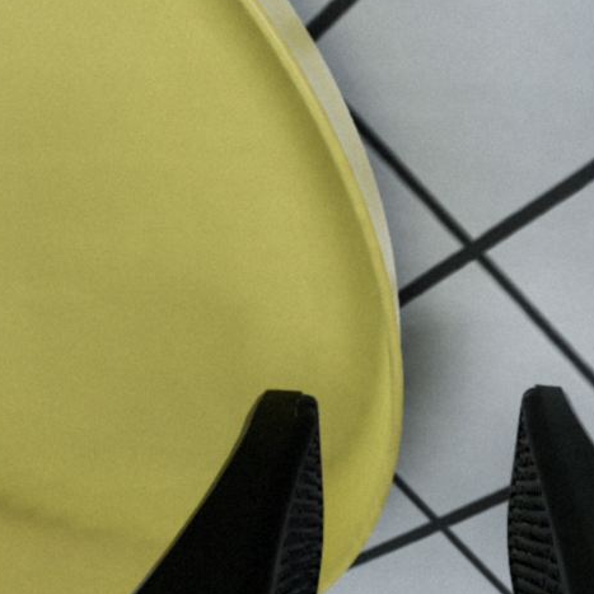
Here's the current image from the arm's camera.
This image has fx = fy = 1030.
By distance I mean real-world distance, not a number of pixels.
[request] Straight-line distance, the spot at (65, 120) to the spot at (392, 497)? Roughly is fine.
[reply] 3 inches
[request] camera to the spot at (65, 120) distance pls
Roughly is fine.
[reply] 7 inches
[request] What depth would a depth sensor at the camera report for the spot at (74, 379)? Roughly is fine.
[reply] 8 inches
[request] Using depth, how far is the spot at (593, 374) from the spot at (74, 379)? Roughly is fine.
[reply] 4 inches
